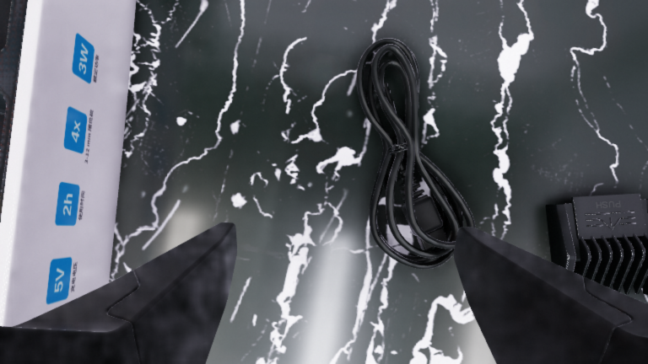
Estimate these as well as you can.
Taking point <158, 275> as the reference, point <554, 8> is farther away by 0.125 meters.
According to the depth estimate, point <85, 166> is 0.157 meters from the camera.
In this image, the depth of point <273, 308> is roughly 0.181 meters.
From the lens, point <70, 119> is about 0.146 meters away.
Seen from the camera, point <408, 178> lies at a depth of 0.171 meters.
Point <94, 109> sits 0.161 meters from the camera.
